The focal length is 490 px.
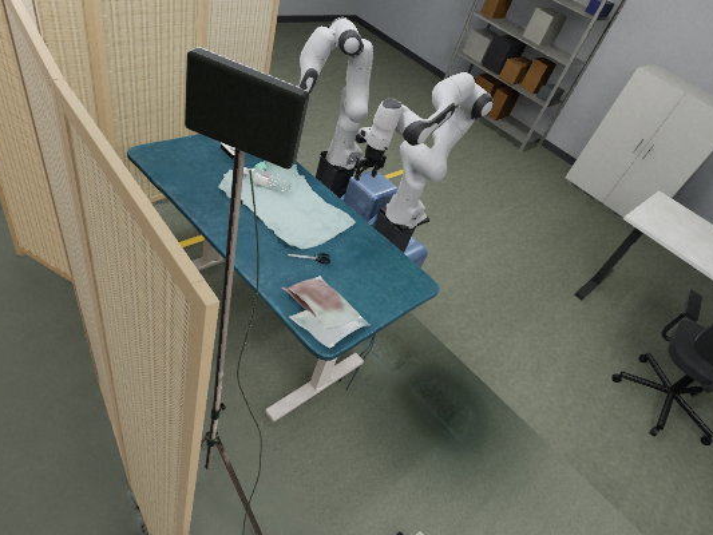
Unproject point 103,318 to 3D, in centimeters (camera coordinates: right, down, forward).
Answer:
(-59.9, 12.2, 116.6)

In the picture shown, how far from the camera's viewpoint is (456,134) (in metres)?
2.11

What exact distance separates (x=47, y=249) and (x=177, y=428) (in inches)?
78.69

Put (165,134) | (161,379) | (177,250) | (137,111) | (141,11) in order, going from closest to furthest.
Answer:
(177,250) < (161,379) < (141,11) < (137,111) < (165,134)

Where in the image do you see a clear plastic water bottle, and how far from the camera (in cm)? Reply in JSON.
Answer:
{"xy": [280, 185], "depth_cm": 224.1}

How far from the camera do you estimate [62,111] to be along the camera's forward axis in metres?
0.80

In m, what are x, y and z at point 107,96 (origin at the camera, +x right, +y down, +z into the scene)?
(-1.216, -0.835, 2.404)

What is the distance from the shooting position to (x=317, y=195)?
2340 millimetres

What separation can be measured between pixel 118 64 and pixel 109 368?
5.491 feet

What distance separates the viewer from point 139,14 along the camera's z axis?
7.466 ft

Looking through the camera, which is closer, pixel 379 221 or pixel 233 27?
pixel 379 221

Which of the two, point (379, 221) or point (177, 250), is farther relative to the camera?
point (379, 221)

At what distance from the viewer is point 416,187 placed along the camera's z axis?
221.9 centimetres

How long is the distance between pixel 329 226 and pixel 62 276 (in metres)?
1.43

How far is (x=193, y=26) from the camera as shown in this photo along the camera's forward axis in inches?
99.45

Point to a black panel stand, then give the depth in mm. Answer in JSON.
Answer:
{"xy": [234, 98], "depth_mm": 862}

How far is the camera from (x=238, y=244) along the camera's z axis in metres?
1.98

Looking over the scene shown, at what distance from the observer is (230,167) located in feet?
7.65

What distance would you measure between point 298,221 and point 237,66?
4.392ft

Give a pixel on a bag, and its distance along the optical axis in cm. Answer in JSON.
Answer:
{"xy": [331, 308], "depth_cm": 178.6}
